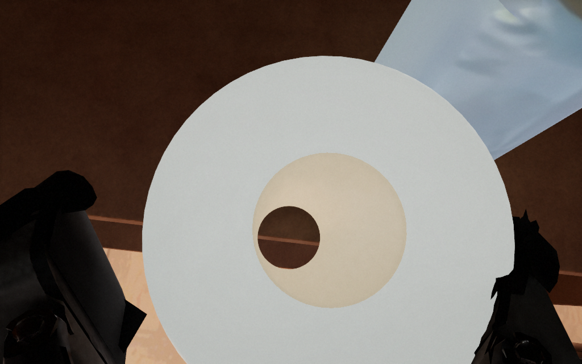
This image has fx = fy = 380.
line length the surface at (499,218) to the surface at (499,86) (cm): 10.7
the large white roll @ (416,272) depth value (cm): 9.7
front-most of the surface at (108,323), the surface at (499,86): surface at (108,323)
